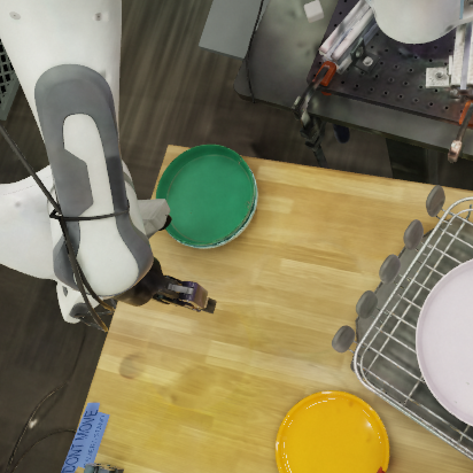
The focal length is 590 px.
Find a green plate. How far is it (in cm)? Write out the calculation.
Position in the image: (216, 192)
Edge pixels: (192, 148), (220, 240)
Size in pixels = √((220 − 192)² + (240 − 148)²) = 96 px
Real size ≈ 17.8 cm
Depth = focal length × real size ÷ size in pixels = 590 × 17.8 ÷ 96 = 109.4 cm
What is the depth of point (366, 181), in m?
1.011
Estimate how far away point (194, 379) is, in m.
0.988
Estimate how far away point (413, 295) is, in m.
0.929
